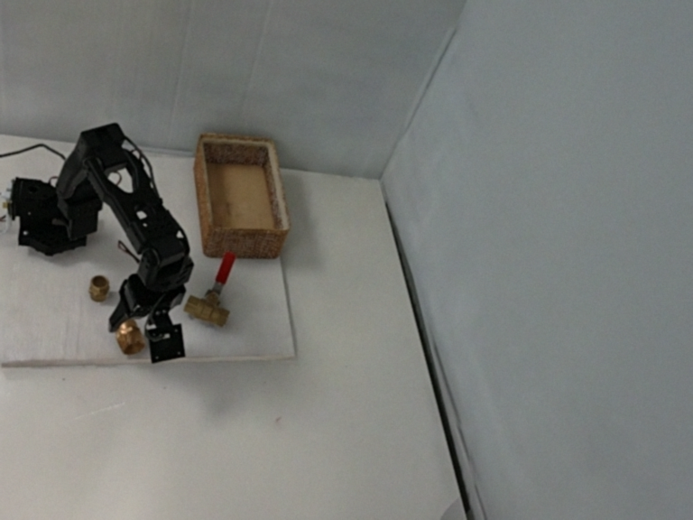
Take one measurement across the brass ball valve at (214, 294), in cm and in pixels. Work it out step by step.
Actual size ≈ 10.2 cm
Endpoints: (202, 320), (234, 254)
Size in pixels = √((234 - 202)² + (320 - 254)²) = 73 px
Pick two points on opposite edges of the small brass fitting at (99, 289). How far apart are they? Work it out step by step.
Actual size ≈ 3.7 cm
Endpoints: (99, 275), (99, 302)
Size in pixels = 302 - 275 = 27 px
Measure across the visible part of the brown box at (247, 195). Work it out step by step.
Actual size ≈ 13.8 cm
Endpoints: (196, 201), (284, 191)
Size in pixels = √((284 - 196)² + (201 - 191)²) = 89 px
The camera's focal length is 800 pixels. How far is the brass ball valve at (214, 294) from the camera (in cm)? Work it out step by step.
Distance = focal length × actual size / size in pixels = 800 × 10.2 / 73 = 111.8 cm
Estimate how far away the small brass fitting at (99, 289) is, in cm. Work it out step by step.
Distance = focal length × actual size / size in pixels = 800 × 3.7 / 27 = 109.6 cm
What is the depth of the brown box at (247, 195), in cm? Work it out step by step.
Distance = focal length × actual size / size in pixels = 800 × 13.8 / 89 = 124.0 cm
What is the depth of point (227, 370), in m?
1.096
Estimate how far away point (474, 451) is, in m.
1.097
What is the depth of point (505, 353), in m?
1.033
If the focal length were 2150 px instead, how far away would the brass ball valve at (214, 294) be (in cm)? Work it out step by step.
Distance = focal length × actual size / size in pixels = 2150 × 10.2 / 73 = 300.4 cm
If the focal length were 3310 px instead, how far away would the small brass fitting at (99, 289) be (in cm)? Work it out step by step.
Distance = focal length × actual size / size in pixels = 3310 × 3.7 / 27 = 453.6 cm
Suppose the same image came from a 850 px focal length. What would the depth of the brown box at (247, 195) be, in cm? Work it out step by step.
Distance = focal length × actual size / size in pixels = 850 × 13.8 / 89 = 131.8 cm
